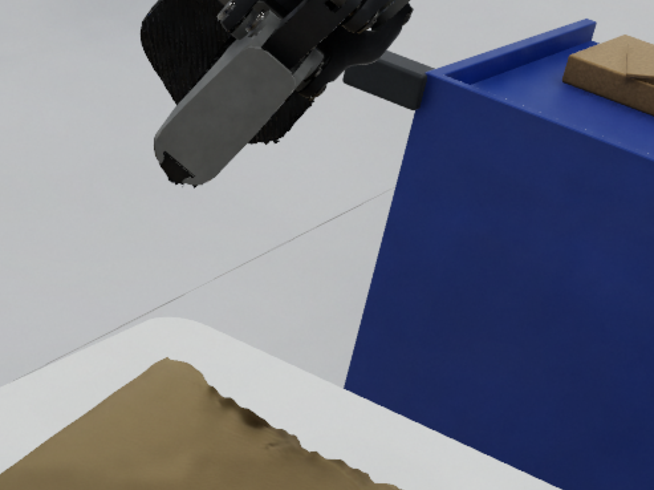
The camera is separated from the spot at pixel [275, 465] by 0.70 m.
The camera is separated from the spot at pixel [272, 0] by 0.50 m.
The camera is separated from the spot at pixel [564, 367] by 1.55 m.
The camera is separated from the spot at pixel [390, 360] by 1.65 m.
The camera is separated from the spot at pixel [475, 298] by 1.58 m.
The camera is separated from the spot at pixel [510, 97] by 1.62 m.
